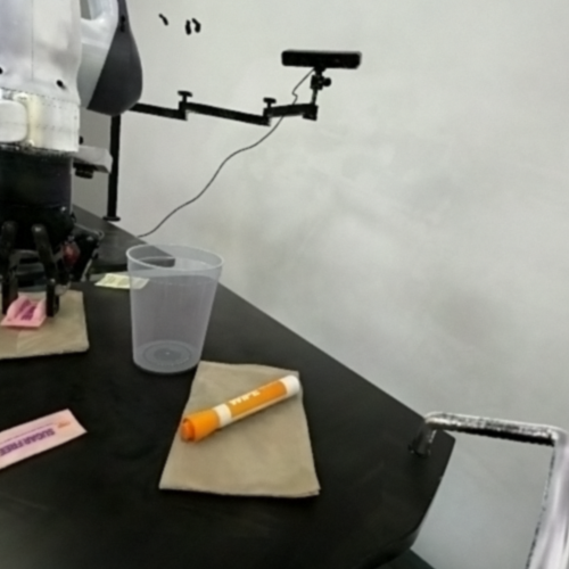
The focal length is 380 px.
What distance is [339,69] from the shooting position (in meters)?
1.15

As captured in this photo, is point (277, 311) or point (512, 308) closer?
point (512, 308)

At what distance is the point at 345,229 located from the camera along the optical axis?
1.22 metres

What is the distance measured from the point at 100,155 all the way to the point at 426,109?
0.87m

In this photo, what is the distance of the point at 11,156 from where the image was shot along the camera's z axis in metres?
0.34

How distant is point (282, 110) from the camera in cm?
92.8

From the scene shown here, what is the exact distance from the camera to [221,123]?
1546 mm

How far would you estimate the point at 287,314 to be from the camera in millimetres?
1443

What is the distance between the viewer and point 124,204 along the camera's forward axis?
2200 millimetres

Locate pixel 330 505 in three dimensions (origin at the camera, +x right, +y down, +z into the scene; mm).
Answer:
(31, 148, 265)

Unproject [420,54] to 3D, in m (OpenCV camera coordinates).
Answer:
(0.365, -0.620, 0.982)

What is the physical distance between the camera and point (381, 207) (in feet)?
3.68

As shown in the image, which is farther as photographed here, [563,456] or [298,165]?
[298,165]

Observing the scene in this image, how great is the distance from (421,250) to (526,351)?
1.153 feet

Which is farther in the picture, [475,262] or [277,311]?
[277,311]

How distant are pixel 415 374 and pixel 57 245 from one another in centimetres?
100.7

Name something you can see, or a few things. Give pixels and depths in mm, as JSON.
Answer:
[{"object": "orange marker", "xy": [232, 413], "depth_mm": 314}, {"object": "clear cup", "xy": [188, 285], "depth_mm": 340}, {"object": "pink packet", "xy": [25, 316], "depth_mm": 413}]

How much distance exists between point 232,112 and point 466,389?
98.1 cm
